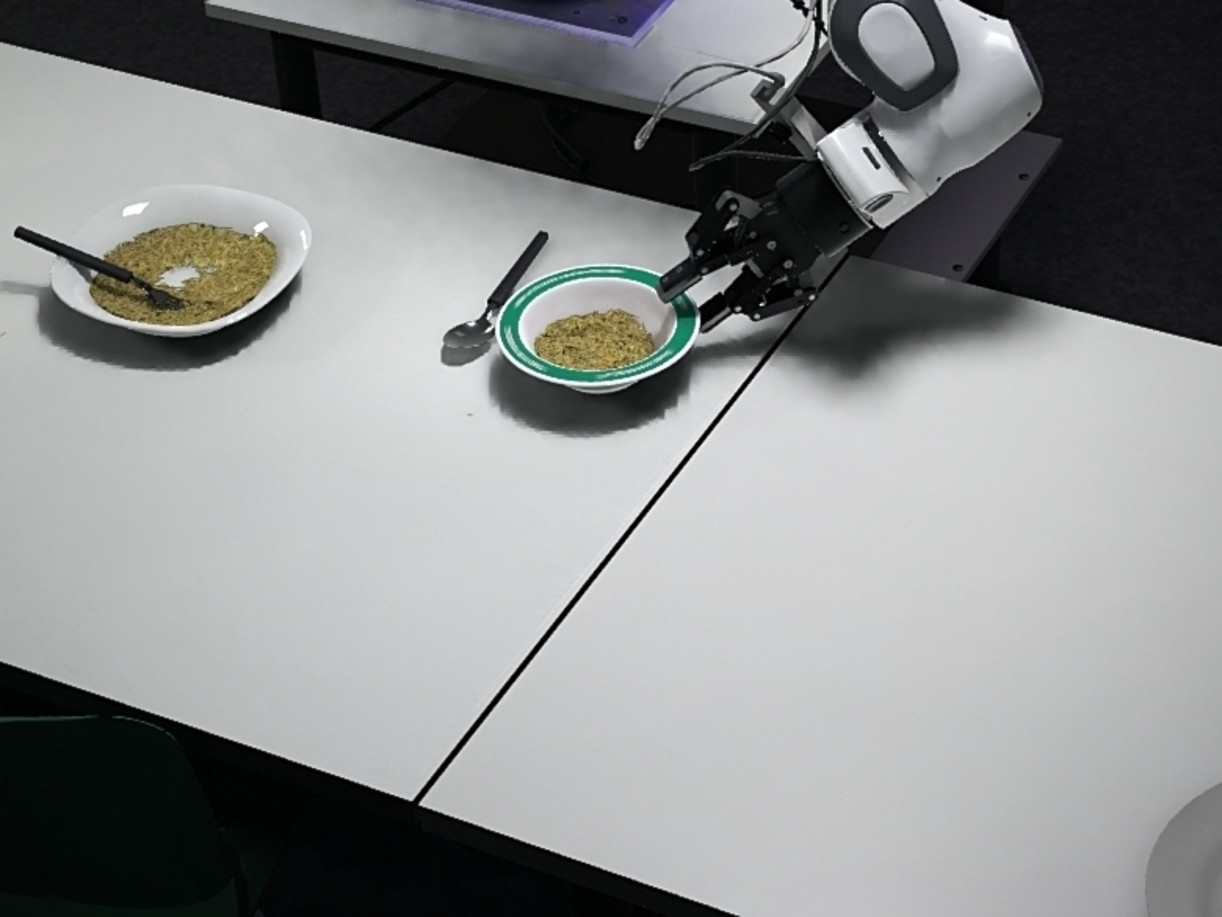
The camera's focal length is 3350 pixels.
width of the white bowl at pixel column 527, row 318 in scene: 17 cm
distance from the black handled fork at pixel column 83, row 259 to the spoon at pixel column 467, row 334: 34 cm
